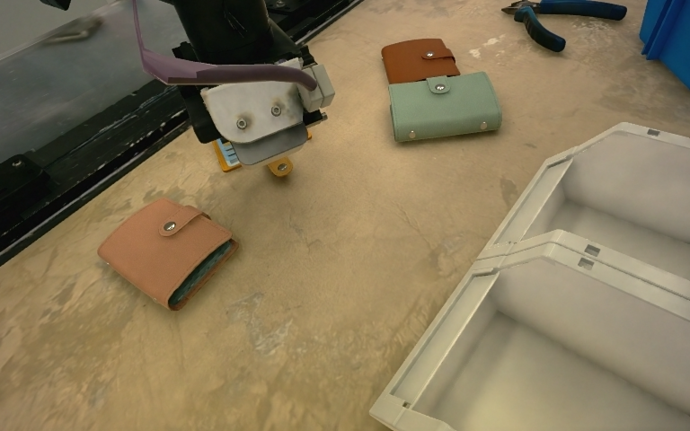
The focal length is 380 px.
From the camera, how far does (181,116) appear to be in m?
0.502

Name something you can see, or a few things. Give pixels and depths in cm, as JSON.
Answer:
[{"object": "green card holder", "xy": [432, 115], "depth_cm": 38.3}, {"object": "blue handled pliers", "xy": [604, 9], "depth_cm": 49.1}, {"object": "pink card holder", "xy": [173, 253], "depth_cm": 31.4}]

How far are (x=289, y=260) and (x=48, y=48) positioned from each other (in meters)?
0.738

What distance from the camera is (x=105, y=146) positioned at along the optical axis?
471mm

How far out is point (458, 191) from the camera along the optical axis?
0.343 metres

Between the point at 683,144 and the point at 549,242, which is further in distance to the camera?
the point at 683,144

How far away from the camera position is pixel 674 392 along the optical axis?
0.201m

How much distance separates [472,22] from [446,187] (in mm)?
336

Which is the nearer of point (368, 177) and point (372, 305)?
point (372, 305)

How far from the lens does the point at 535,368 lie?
0.760 ft

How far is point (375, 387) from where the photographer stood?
0.244 m

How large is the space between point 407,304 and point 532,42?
16.04 inches

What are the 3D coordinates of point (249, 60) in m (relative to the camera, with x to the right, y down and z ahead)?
(-0.064, -0.104, 0.257)

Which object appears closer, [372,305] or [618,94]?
[372,305]

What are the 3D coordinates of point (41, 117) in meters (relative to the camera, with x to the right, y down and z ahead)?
(-0.431, -0.140, 0.542)

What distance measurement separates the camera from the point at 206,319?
0.296 metres

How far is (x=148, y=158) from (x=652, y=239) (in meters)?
0.494

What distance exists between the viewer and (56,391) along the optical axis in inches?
10.84
